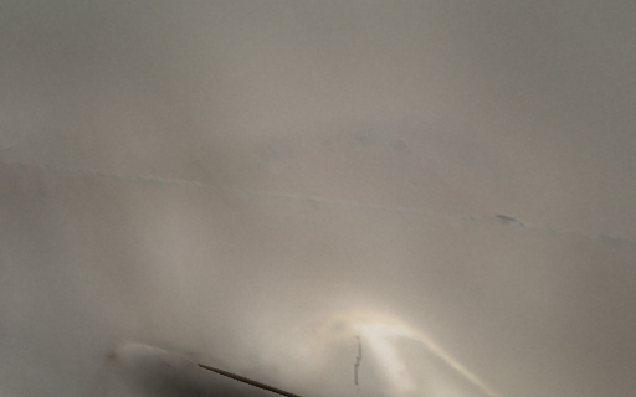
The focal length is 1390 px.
**Question:** What is the depth value of the point at column 235, row 377? Give it in meters. Tell me briefly.
**Answer:** Roughly 1.37 meters.

**Question:** What is the depth value of the point at column 234, row 377? Give it in meters. Tell me briefly.
**Answer:** Approximately 1.37 meters.

